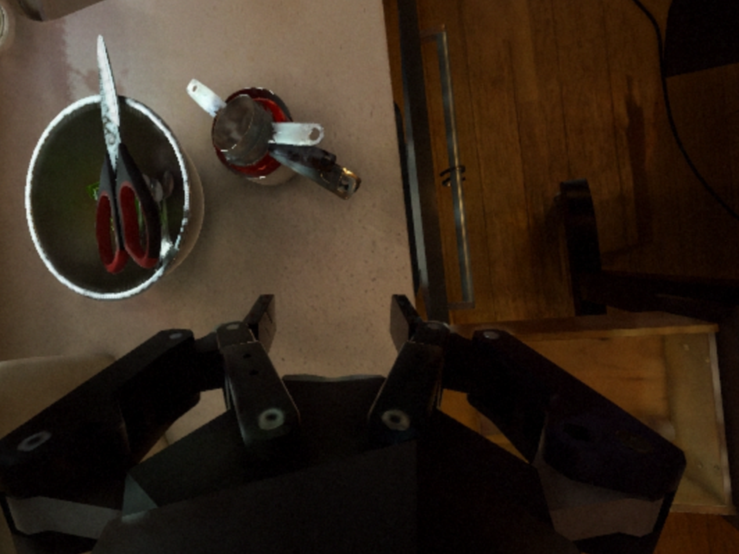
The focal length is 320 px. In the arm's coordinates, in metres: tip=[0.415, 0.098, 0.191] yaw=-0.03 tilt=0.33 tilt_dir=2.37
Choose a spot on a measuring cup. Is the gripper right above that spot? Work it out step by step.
Measuring cup: pixel (259, 172)
Spot straight below the gripper: (371, 283)
Offset right in the picture ≈ -0.102 m
Offset up in the picture ≈ 0.108 m
Picture right, in the arm's axes = (cos(yaw), sin(yaw)) = (cos(-0.03), sin(-0.03)) = (1.000, -0.030)
Picture up, in the arm's axes = (-sin(yaw), cos(yaw)) = (0.030, 1.000)
Move = offset right × picture right + offset up × picture up = -0.102 × (1.000, -0.030) + 0.108 × (0.030, 1.000) = (-0.099, 0.111) m
Goal = tip + move = (0.415, 0.098) + (-0.099, 0.111) = (0.316, 0.209) m
Length of the move = √((-0.099)² + 0.111²) = 0.149 m
Lined up (within 0.02 m)? 0.149 ≥ 0.02, so no
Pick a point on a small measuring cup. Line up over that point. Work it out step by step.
Small measuring cup: pixel (228, 135)
Spot straight below the gripper: (371, 283)
Offset right in the picture ≈ -0.134 m
Offset up in the picture ≈ 0.146 m
Picture right, in the arm's axes = (cos(yaw), sin(yaw)) = (cos(-0.03), sin(-0.03)) = (1.000, -0.030)
Picture up, in the arm's axes = (-sin(yaw), cos(yaw)) = (0.030, 1.000)
Move = offset right × picture right + offset up × picture up = -0.134 × (1.000, -0.030) + 0.146 × (0.030, 1.000) = (-0.130, 0.150) m
Goal = tip + move = (0.415, 0.098) + (-0.130, 0.150) = (0.285, 0.248) m
Length of the move = √((-0.130)² + 0.150²) = 0.198 m
Lined up to begin with (within 0.02 m)? 0.198 ≥ 0.02, so no
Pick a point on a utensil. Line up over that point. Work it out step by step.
Utensil: pixel (118, 183)
Spot straight below the gripper: (371, 283)
Offset right in the picture ≈ -0.217 m
Offset up in the picture ≈ 0.094 m
Picture right, in the arm's axes = (cos(yaw), sin(yaw)) = (cos(-0.03), sin(-0.03)) = (1.000, -0.030)
Picture up, in the arm's axes = (-sin(yaw), cos(yaw)) = (0.030, 1.000)
Move = offset right × picture right + offset up × picture up = -0.217 × (1.000, -0.030) + 0.094 × (0.030, 1.000) = (-0.214, 0.101) m
Goal = tip + move = (0.415, 0.098) + (-0.214, 0.101) = (0.201, 0.199) m
Length of the move = √((-0.214)² + 0.101²) = 0.237 m
Lined up to begin with (within 0.02 m)? 0.237 ≥ 0.02, so no
